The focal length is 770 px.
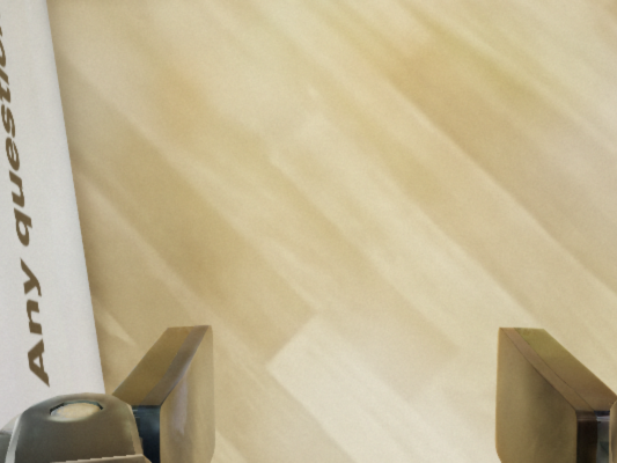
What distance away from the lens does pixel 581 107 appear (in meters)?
0.290

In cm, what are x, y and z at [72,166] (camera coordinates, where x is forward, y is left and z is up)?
(29.4, 8.9, 2.5)

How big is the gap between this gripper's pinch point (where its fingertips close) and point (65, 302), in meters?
0.152

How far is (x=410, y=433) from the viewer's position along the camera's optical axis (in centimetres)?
26.8

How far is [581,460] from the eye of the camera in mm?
87

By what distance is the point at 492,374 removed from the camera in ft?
0.888

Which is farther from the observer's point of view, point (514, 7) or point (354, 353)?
point (514, 7)

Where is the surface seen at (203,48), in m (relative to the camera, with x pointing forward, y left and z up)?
(0.302, 0.041, 0.072)

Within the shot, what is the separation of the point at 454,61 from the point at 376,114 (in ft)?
0.120

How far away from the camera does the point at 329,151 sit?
0.291 meters

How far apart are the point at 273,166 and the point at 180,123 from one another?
4.0 cm

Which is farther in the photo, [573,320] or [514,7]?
[514,7]

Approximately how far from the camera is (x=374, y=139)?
291mm

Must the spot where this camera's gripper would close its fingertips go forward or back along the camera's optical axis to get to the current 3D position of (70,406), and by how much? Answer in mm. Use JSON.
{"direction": "back", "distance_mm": 46}

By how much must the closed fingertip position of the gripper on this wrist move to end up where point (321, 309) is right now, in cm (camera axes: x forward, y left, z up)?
(15.0, 0.3, -0.3)

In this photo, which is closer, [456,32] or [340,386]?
[340,386]

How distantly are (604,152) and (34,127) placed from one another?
0.668 feet

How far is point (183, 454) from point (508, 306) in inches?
7.74

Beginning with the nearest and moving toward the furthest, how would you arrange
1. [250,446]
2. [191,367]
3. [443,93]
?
1. [191,367]
2. [250,446]
3. [443,93]

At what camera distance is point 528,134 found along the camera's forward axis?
0.947 ft

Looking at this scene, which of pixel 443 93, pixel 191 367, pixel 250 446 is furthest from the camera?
pixel 443 93

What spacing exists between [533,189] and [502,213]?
15 mm

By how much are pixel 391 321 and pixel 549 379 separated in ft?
0.587

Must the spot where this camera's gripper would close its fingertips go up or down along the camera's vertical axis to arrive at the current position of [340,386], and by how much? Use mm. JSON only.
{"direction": "down", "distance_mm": 30}

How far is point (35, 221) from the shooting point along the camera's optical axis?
0.240 meters

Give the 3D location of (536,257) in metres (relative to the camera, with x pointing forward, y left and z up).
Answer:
(0.279, -0.083, -0.009)

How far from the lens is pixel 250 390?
0.897 feet
